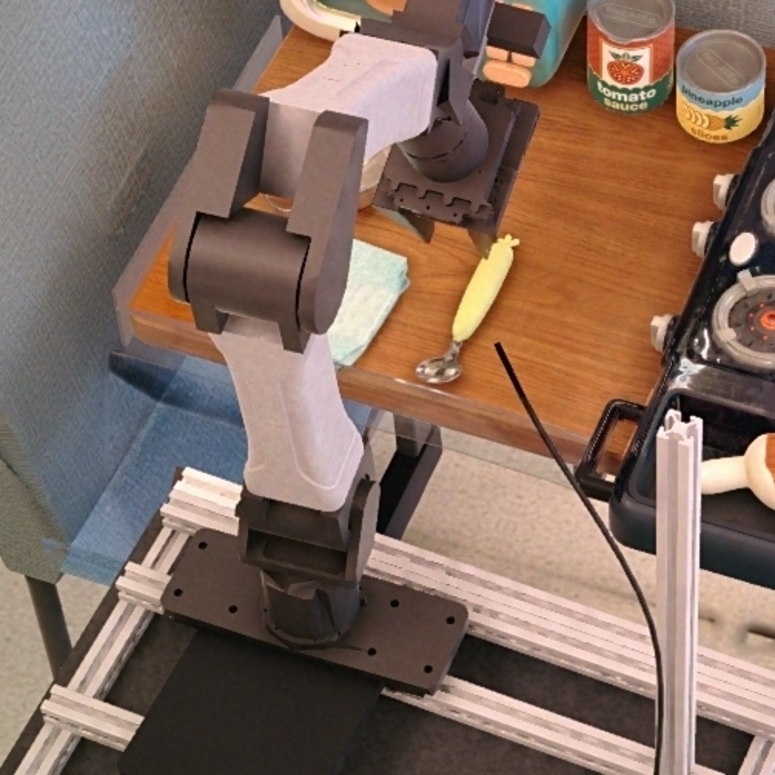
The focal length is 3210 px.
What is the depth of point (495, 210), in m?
2.210
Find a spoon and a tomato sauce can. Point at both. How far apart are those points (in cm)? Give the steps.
Spoon: pixel (469, 316), depth ≈ 230.7 cm
Tomato sauce can: pixel (644, 43), depth ≈ 238.6 cm
Offset across the image ≈ 23.8 cm
Depth offset = 238.6 − 230.7 = 7.9 cm
Straight-line distance = √(offset across the image² + depth offset²) = √(23.8² + 7.9²) = 25.1 cm
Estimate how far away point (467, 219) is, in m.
2.212
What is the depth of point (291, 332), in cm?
184.3
